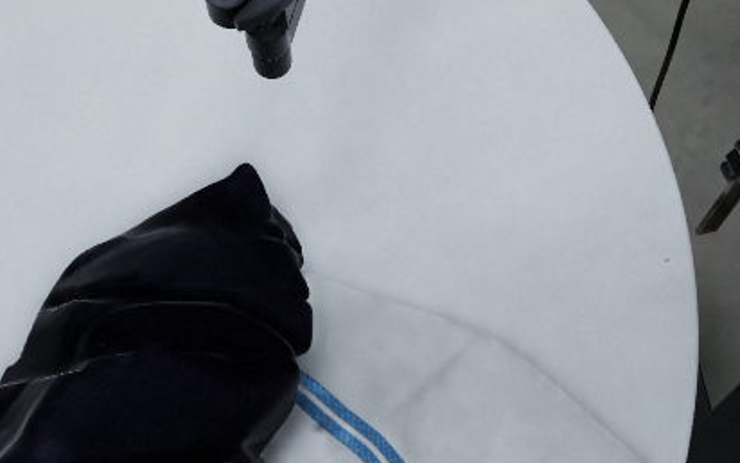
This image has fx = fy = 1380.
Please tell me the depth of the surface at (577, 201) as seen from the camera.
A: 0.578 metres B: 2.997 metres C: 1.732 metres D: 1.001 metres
D
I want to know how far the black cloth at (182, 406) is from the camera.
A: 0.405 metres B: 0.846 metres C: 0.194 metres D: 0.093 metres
B
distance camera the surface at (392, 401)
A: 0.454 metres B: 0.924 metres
B
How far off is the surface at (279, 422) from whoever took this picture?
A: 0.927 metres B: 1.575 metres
A
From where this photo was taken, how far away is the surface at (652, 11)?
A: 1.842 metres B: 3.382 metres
A
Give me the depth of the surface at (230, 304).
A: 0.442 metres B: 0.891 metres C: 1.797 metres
B
